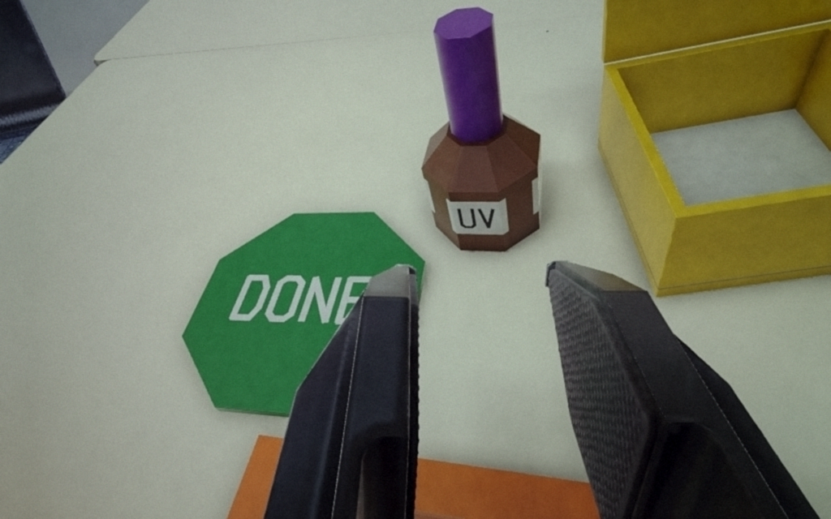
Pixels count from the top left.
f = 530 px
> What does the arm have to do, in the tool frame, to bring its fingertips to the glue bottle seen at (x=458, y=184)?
Using the gripper's own axes, the move from the fingertips to the glue bottle seen at (x=458, y=184) is 4 mm to the left, 19 mm down and 89 mm forward.
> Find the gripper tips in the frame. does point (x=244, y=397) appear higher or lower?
In the frame, point (x=244, y=397) appears lower than the gripper tips.
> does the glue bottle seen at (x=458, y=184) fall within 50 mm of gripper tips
No.
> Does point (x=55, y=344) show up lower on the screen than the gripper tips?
Yes.
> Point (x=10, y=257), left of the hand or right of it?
Aligning the TCP with point (x=10, y=257) requires a shift to the left.
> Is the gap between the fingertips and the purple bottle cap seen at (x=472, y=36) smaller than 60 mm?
No.
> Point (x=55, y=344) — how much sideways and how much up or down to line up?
The alignment correction needed for point (x=55, y=344) in the gripper's own frame is 178 mm to the left and 95 mm down.
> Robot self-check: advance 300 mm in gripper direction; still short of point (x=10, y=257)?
No.
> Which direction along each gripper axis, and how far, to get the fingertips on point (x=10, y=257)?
The hand-frame displacement from the fingertips to point (x=10, y=257) is 235 mm to the left, 86 mm down and 141 mm forward.
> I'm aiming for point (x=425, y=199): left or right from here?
For alignment with point (x=425, y=199), the direction of travel is left.
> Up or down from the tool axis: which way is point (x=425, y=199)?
For pointing at point (x=425, y=199), the required vertical shift in the gripper's frame is down.
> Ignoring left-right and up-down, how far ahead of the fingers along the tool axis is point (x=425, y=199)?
Along where the gripper points, the separation between its tips and point (x=425, y=199) is 133 mm.
